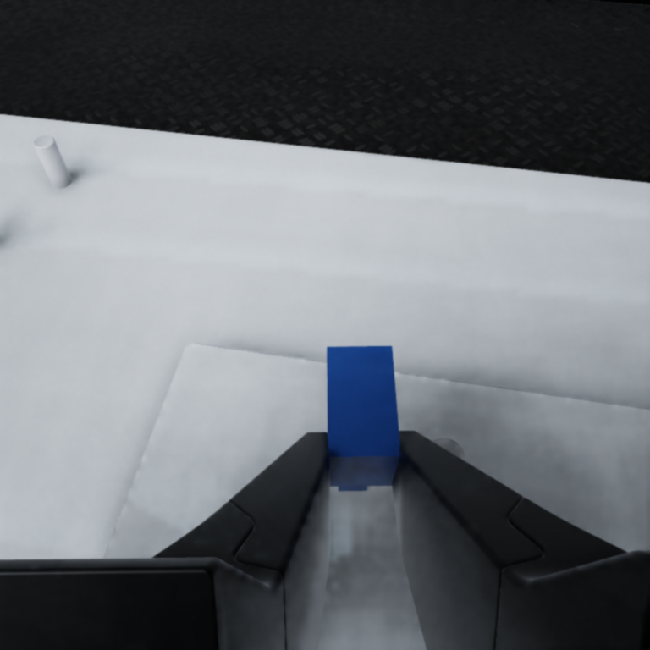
[request] Camera-to-spot at (413, 494) range? Roughly is fine.
[reply] 9 cm
[request] Let me know the depth of the spot at (547, 440). Roughly is fine.
[reply] 15 cm
[request] How distant is the spot at (85, 347) from the spot at (312, 391)? Roughly is fine.
[reply] 8 cm
[request] The spot at (312, 391) vs the spot at (399, 309): is the first one farther from the camera? Write 1 for yes and 0 for no.
[reply] 0
[request] Which of the spot at (308, 19) and the spot at (91, 133) is at the front, depth-wise?
[reply] The spot at (91, 133)
[request] please estimate depth for the spot at (85, 347)
Roughly is fine.
[reply] 19 cm
